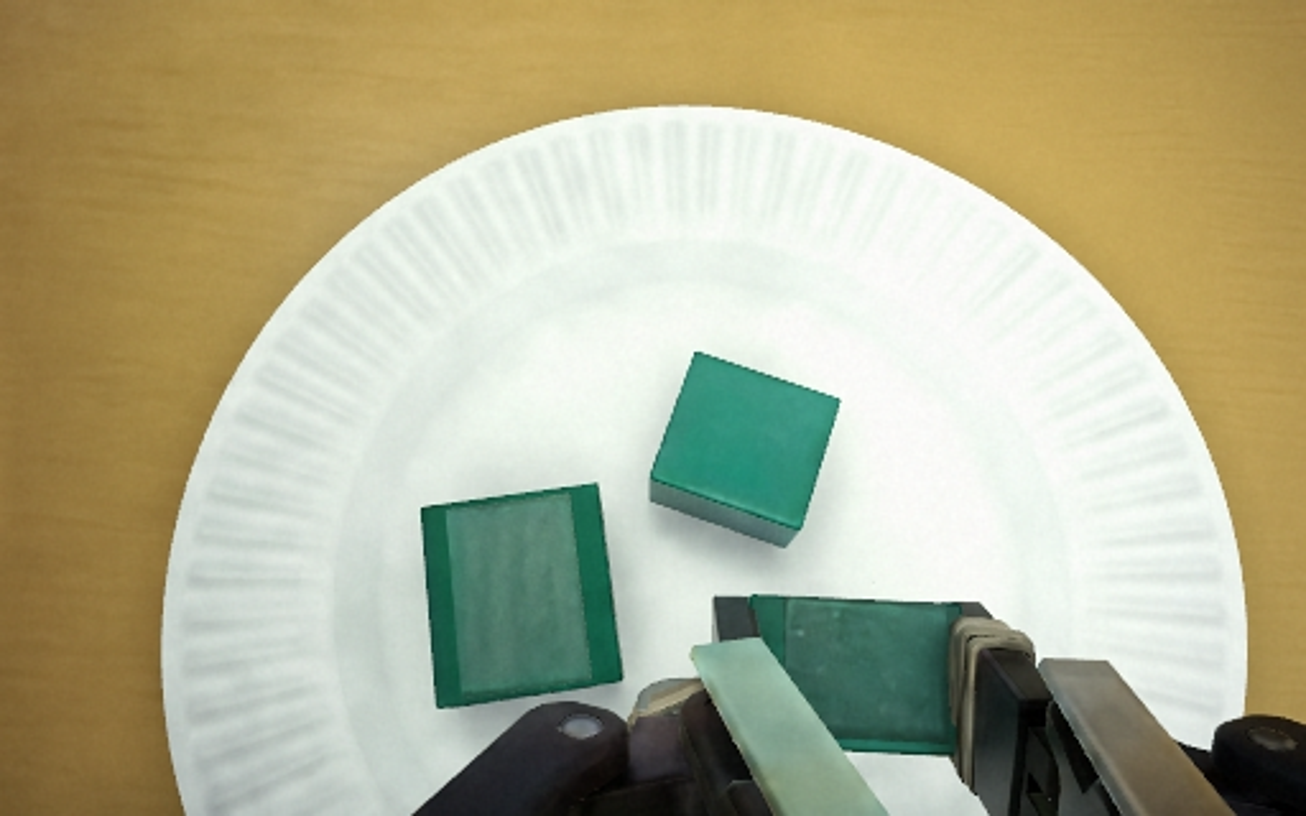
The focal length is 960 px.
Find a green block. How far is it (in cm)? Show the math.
Position in the image: (751, 465)
Edges: (668, 425), (818, 475)
Size in the image = √((818 - 668)² + (475 - 425)²) = 158 px
Actual size ≈ 3.4 cm
Distance from the camera = focal length · actual size / size in the image = 960 · 3.4 / 158 = 20.7 cm
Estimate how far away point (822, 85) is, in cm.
26.6
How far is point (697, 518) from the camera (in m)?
0.227
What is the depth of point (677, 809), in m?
0.116
